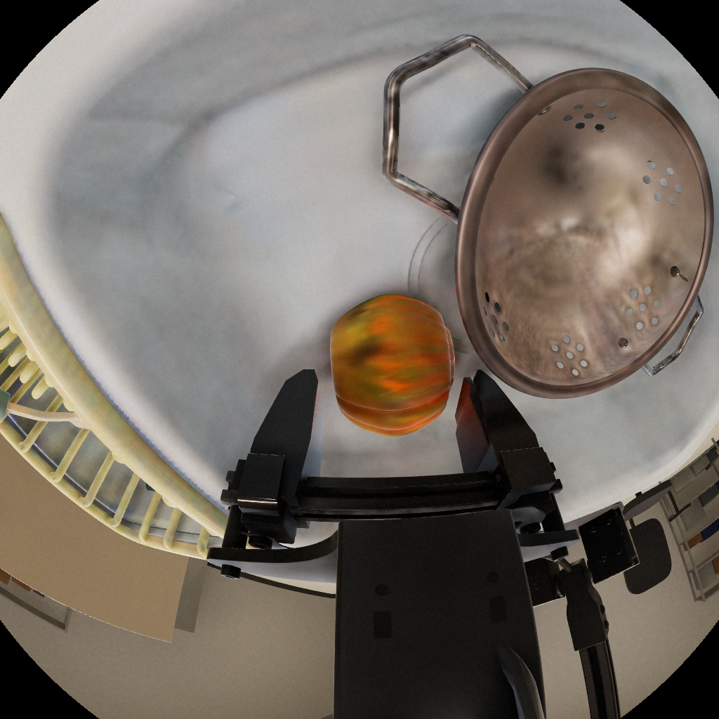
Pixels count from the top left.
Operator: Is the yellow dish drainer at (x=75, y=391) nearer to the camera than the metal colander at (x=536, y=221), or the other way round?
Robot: The yellow dish drainer.
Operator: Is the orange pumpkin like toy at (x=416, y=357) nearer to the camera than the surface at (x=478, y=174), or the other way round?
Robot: The surface at (x=478, y=174).
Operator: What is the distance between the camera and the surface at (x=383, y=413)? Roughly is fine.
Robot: 11 centimeters.
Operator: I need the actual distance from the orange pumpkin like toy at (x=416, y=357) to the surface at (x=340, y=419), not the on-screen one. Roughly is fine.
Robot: 7 centimeters.
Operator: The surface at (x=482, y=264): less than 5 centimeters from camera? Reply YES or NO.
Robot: NO.
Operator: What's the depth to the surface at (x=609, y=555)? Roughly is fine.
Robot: 12 centimeters.
